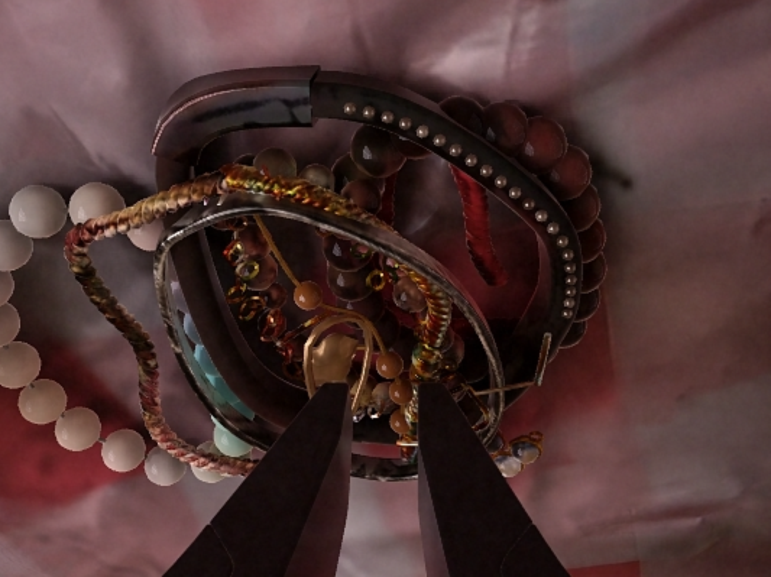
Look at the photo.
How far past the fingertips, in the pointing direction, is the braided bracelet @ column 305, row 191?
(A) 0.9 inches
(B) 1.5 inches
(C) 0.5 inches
A
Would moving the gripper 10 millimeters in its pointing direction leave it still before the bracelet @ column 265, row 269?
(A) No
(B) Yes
B
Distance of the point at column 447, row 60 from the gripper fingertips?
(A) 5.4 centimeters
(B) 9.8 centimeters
A
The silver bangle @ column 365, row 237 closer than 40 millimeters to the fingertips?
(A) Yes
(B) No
A
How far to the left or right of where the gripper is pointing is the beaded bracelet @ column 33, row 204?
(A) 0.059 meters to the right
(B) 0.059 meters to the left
B
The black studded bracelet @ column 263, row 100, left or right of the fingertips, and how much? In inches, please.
0.7 inches to the left.
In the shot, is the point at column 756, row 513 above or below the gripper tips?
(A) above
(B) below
B
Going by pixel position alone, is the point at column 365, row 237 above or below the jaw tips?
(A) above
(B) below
A
